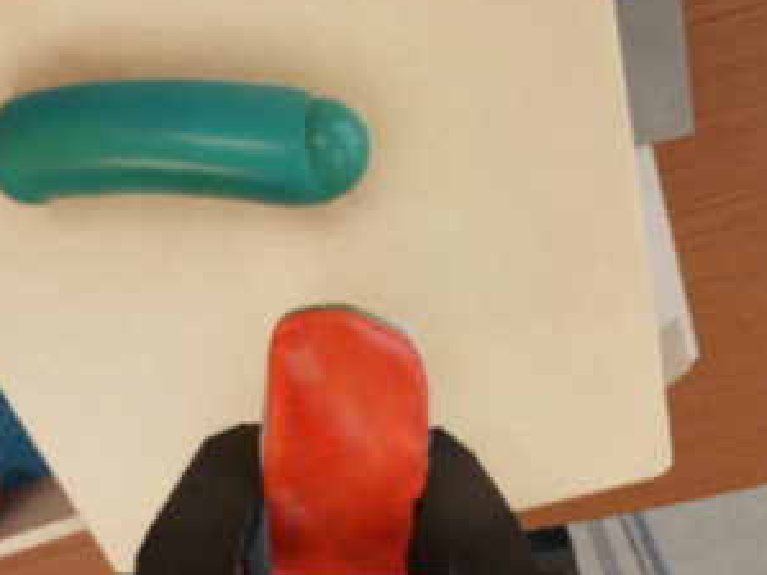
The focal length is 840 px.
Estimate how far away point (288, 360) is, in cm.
13.4
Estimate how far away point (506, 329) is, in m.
0.187
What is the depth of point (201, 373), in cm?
19.3
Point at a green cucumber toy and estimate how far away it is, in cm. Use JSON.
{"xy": [247, 147], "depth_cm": 14.3}
